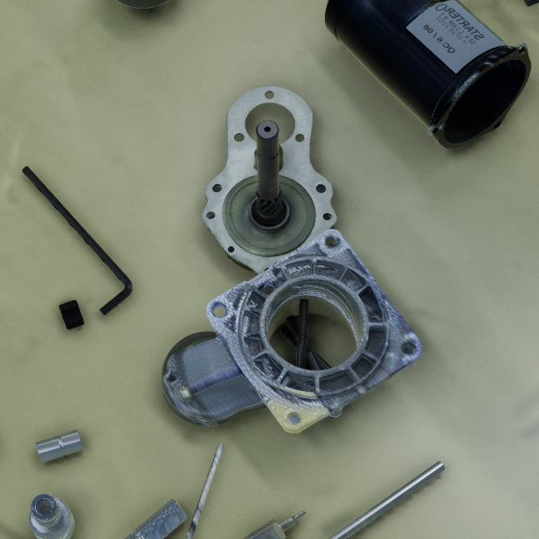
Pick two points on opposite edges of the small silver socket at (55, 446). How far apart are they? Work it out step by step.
Actual size ≈ 2.4 cm
Opposite edges: (38, 452), (80, 439)
Size in pixels = sqrt((80 - 38)^2 + (452 - 439)^2) = 44 px
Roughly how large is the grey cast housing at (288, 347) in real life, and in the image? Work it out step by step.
Actual size ≈ 12.9 cm
Opposite edges: (186, 420), (378, 284)
Size in pixels = sqrt((378 - 186)^2 + (420 - 284)^2) = 235 px
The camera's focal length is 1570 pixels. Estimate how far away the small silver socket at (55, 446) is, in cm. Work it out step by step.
Depth = focal length * actual size / size in pixels = 1570 * 2.4 / 44 = 85.6 cm
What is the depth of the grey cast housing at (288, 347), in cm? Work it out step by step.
Depth = focal length * actual size / size in pixels = 1570 * 12.9 / 235 = 86.2 cm
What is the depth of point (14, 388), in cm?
88.8
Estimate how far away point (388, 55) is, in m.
0.915
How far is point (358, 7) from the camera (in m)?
0.924
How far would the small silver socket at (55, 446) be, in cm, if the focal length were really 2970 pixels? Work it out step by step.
Depth = focal length * actual size / size in pixels = 2970 * 2.4 / 44 = 162.0 cm
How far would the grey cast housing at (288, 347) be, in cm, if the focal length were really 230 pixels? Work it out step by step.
Depth = focal length * actual size / size in pixels = 230 * 12.9 / 235 = 12.6 cm
